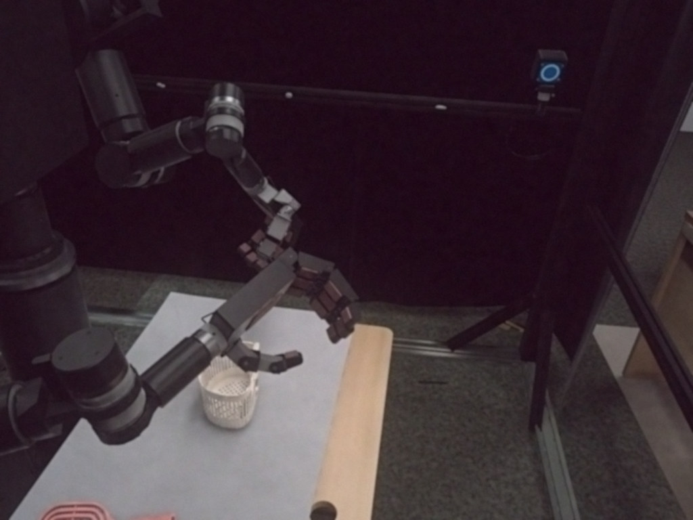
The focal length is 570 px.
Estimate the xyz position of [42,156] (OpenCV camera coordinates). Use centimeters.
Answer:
(-50.6, -17.2, 95.0)

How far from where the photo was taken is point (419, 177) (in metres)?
2.23

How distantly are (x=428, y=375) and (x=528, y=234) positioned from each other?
72.9 cm

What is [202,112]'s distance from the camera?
88.28 inches

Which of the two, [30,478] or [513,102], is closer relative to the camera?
[30,478]

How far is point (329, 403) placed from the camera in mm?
1227

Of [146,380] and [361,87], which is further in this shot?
[361,87]

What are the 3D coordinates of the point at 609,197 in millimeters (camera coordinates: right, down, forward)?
(931, -222, 2024)

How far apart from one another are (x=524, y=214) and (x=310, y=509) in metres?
1.68

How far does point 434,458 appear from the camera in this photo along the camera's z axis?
1.95m

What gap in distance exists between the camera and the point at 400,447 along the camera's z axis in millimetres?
1982

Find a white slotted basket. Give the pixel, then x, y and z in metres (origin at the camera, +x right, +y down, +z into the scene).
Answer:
[225, 377], at (-0.269, 0.260, 1.263)

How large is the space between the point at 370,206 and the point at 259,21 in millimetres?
806

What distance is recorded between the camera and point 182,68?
214.3 centimetres

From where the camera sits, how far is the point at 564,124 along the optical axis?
2.14 m

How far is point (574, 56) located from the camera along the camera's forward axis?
2004 mm

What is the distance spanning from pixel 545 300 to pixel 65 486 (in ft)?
5.62

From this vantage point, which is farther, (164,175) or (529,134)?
(529,134)
